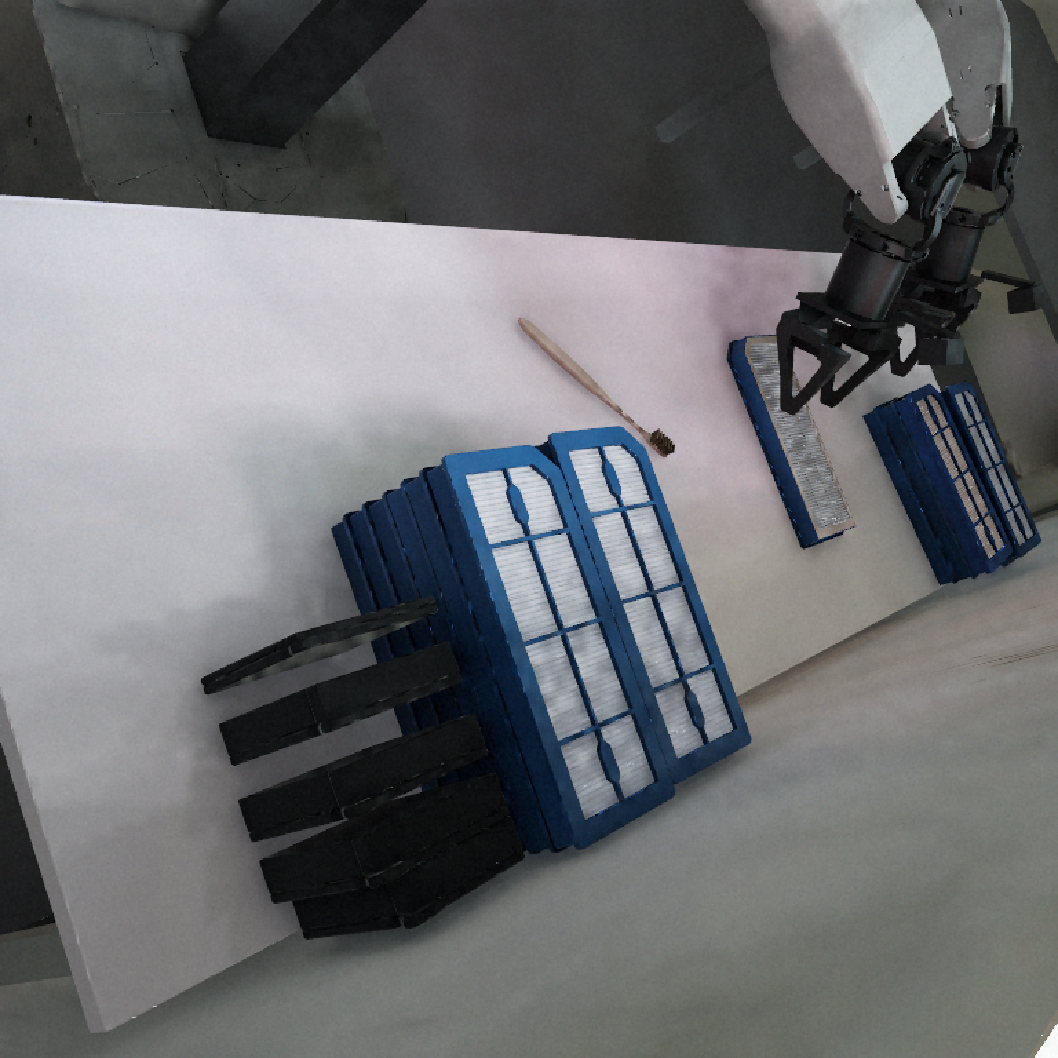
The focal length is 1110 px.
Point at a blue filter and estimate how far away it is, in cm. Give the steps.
Pixel: (628, 548)
Opposite edges: (583, 430), (719, 761)
Span in the image = √((719 - 583)² + (761 - 430)²) = 358 px
Actual span ≈ 20.7 cm
Depth = focal length × actual span / span in the image = 1110 × 20.7 / 358 = 64.2 cm
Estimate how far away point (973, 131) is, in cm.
105.5
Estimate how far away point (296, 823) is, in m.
0.511
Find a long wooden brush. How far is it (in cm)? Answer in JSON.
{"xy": [568, 364], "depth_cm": 84.3}
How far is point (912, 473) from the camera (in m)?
1.183
